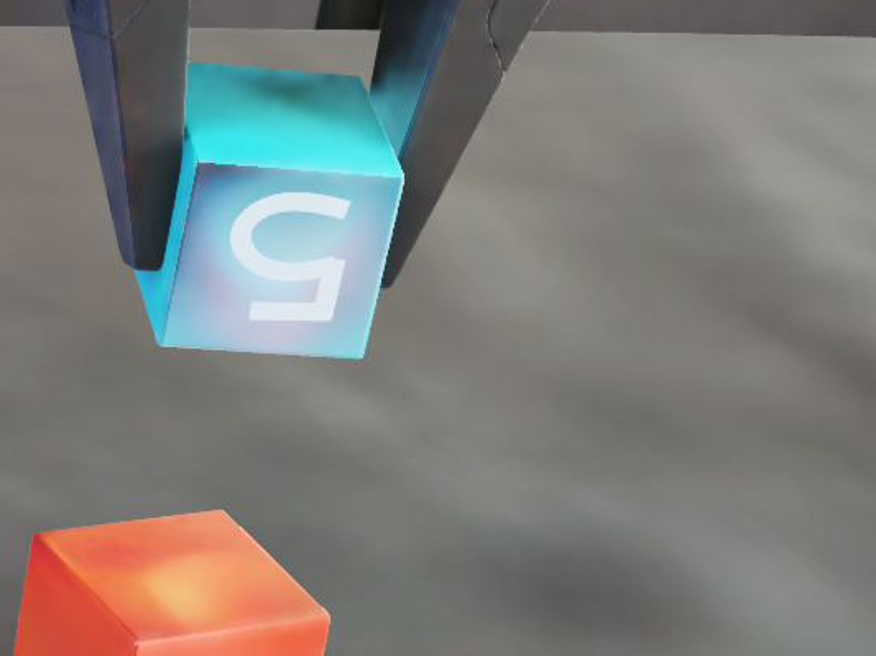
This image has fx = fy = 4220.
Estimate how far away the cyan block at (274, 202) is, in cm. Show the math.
True size ~ 4.2 cm
Opposite edges: (240, 351), (305, 72)
Apparent size = sqrt((305 - 240)**2 + (351 - 72)**2) = 286 px
Distance from the camera = focal length * true size / apparent size = 4220 * 4.2 / 286 = 62.0 cm
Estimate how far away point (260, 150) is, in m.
0.58
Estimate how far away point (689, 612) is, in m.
0.64
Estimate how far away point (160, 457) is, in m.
0.66
